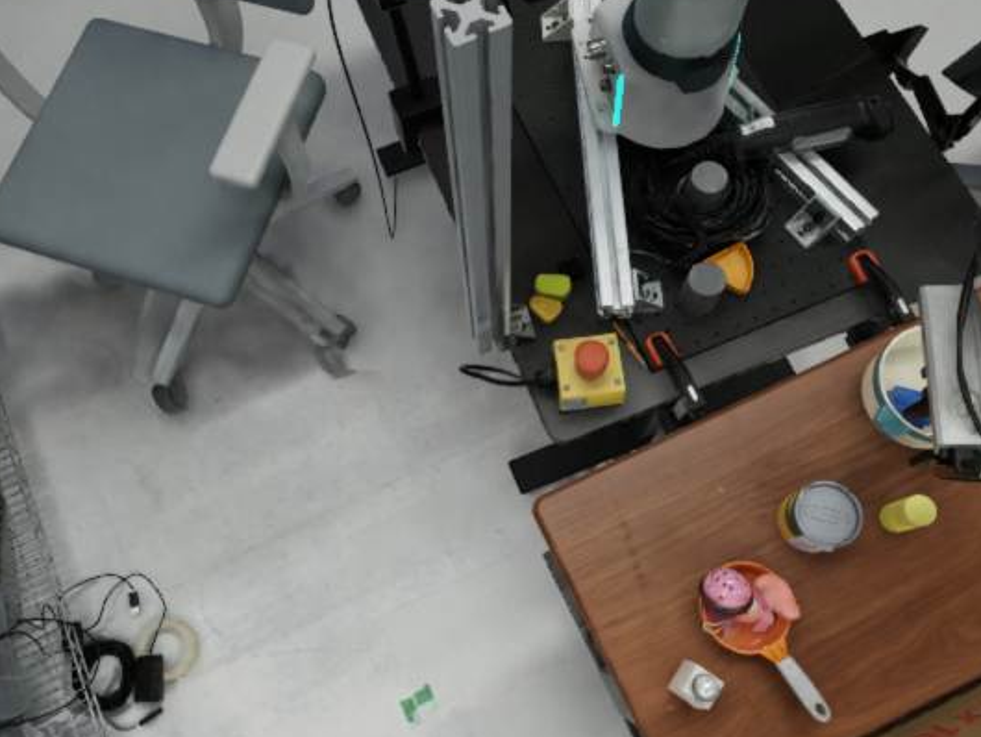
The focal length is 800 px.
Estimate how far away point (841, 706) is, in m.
0.798
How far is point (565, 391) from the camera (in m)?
0.901
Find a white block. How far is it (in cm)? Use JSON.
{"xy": [702, 686], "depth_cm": 73.9}
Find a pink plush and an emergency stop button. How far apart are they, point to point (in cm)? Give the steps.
Pink plush: at (782, 599), depth: about 78.8 cm
Emergency stop button: at (596, 362), depth: about 86.1 cm
Offset across the image: about 28.9 cm
Depth offset = 86.1 - 78.8 = 7.3 cm
Distance = sqrt(offset across the image^2 + depth offset^2) = sqrt(28.9^2 + 7.3^2) = 29.8 cm
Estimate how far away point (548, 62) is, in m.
1.085
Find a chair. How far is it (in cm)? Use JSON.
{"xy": [158, 130], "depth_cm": 137.3}
